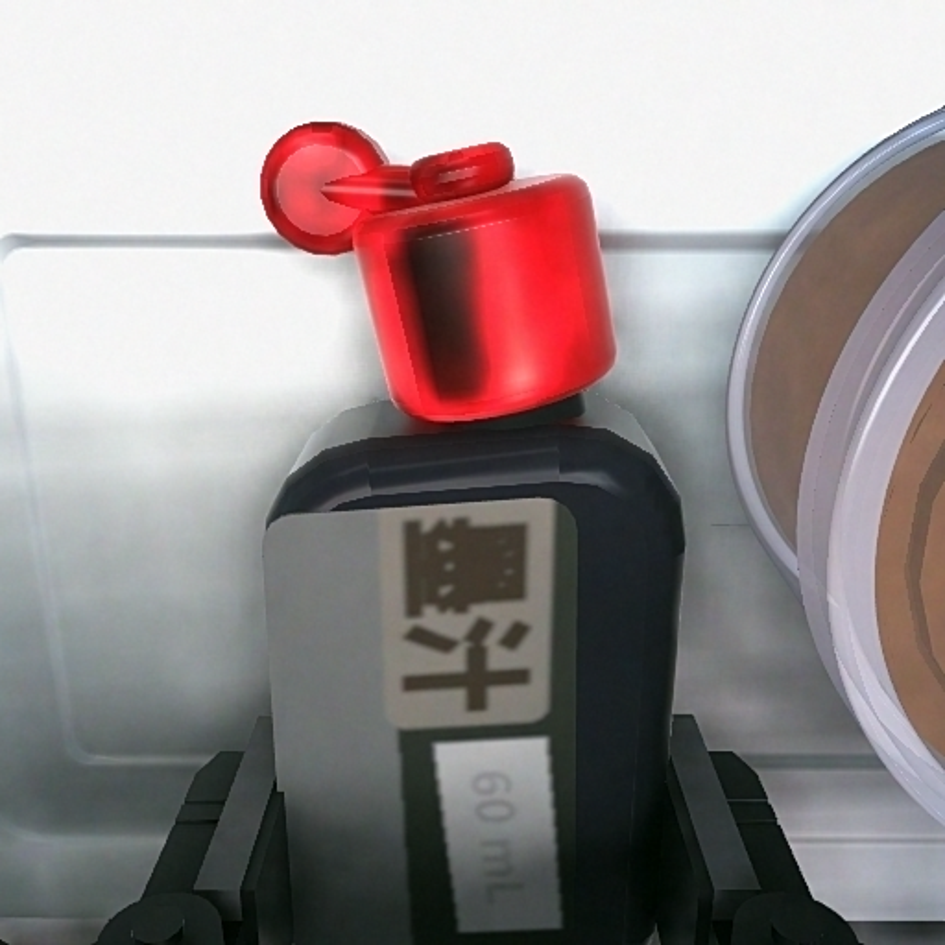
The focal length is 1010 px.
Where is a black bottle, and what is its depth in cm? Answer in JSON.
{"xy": [406, 613], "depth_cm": 11.5}
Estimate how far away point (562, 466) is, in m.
0.110
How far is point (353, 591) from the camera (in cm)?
11.5
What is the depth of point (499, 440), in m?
0.111
